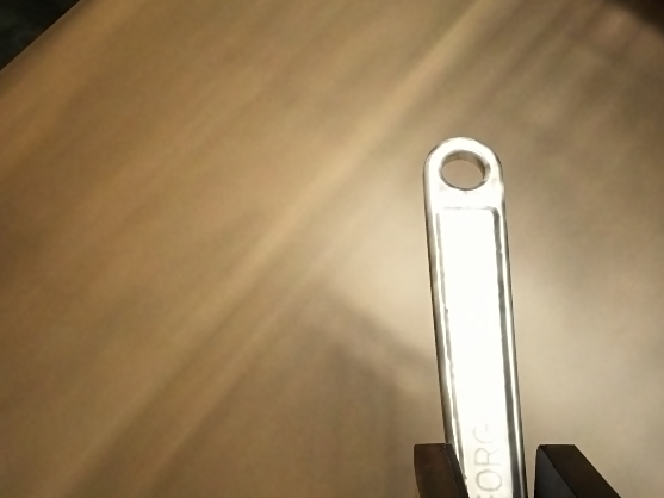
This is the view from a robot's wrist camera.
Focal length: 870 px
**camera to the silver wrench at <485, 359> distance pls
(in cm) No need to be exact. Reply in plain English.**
I'd say 18 cm.

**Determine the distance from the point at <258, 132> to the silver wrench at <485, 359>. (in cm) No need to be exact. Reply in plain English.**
It's about 13 cm.

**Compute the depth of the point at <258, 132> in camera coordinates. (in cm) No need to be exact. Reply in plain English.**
Its depth is about 28 cm.

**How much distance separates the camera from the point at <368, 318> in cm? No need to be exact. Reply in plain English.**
About 25 cm.

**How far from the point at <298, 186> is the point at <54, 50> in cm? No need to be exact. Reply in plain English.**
The distance is about 10 cm.

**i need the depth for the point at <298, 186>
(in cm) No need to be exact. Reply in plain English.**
I'd say 27 cm.

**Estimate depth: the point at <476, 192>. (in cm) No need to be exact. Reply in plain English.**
I'd say 19 cm.

